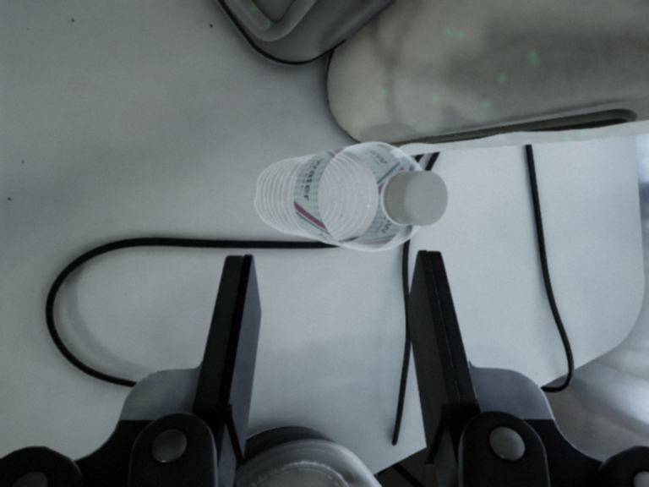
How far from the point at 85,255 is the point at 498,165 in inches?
15.73

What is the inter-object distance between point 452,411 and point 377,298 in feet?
1.25

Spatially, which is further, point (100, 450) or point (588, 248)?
point (588, 248)

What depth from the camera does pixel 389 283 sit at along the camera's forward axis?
459mm

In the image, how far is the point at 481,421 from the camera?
72 mm

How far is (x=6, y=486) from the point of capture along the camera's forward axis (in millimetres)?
65

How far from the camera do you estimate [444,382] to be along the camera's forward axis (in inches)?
3.10

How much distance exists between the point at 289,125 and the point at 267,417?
253mm

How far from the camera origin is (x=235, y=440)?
0.08 m

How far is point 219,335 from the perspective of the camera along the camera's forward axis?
87 mm

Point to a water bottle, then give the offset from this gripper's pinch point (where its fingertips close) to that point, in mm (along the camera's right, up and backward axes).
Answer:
(331, 200), offset (2, 32, -145)

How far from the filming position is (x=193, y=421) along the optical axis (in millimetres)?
72

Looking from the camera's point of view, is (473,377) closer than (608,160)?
Yes

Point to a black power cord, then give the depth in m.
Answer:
(49, 319), 0.325 m

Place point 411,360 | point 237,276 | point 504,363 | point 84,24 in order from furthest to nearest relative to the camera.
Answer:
point 504,363 → point 411,360 → point 84,24 → point 237,276

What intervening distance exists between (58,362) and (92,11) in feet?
0.82

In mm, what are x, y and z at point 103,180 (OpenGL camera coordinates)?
(-161, 46, -346)

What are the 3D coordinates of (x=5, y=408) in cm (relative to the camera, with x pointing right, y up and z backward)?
(-22.3, -11.6, -33.3)

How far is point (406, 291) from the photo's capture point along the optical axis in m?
0.45
